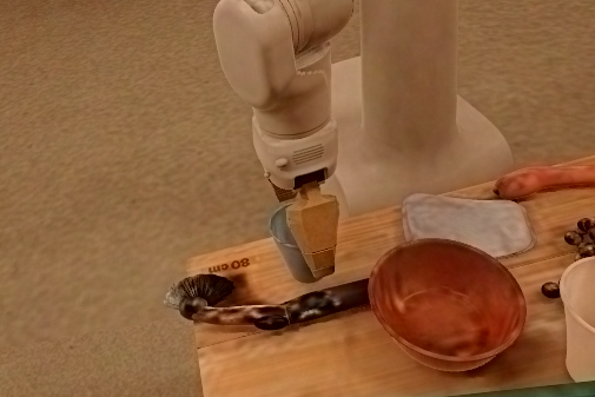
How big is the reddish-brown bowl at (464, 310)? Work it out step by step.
Real size: about 15.0 cm
Opposite edges: (401, 244), (493, 357)
Size in pixels = sqrt((493 - 401)^2 + (357 - 244)^2) = 146 px
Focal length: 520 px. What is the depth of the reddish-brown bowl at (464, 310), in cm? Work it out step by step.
Depth = focal length * real size / size in pixels = 520 * 15.0 / 146 = 53.4 cm
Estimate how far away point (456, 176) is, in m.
1.012
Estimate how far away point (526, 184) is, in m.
0.675
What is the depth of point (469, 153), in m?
1.019
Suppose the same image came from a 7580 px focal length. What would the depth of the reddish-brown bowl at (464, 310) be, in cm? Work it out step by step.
Depth = focal length * real size / size in pixels = 7580 * 15.0 / 146 = 778.8 cm
